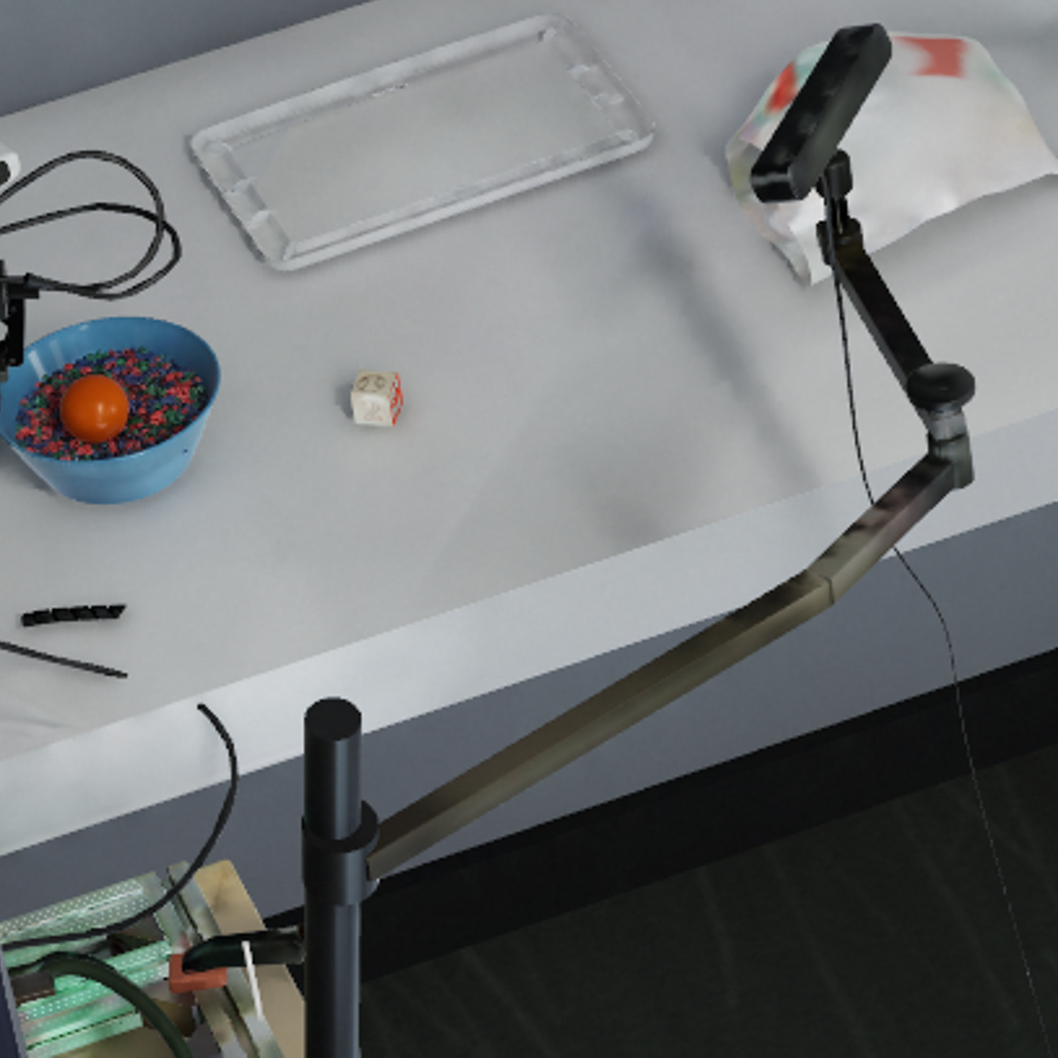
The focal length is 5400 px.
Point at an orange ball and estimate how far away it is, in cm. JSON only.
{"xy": [100, 419], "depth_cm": 401.9}
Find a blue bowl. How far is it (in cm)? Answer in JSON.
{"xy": [92, 479], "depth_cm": 400.4}
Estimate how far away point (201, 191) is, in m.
4.342
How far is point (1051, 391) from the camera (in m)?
3.986
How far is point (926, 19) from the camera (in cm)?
437.8
